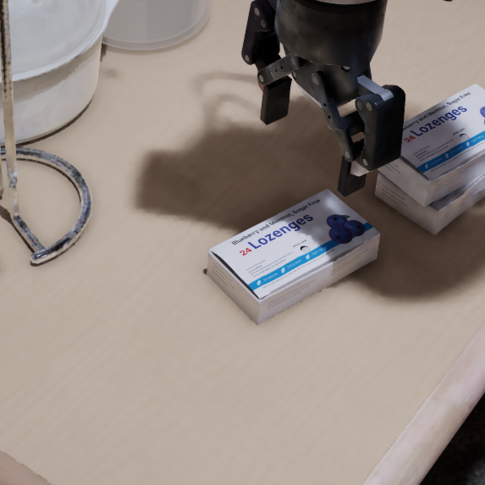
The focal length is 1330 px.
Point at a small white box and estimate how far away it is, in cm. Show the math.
Position in the image: (483, 129)
Edge pixels: (431, 107), (473, 179)
Span in the image = √((473 - 431)² + (179 - 107)²) = 83 px
Real span ≈ 7.1 cm
Distance = focal length · real span / span in the image = 1330 · 7.1 / 83 = 113.8 cm
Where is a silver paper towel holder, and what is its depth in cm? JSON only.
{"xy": [73, 173], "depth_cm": 110.1}
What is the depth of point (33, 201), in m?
1.086
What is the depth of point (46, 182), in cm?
110.4
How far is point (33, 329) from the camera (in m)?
0.985
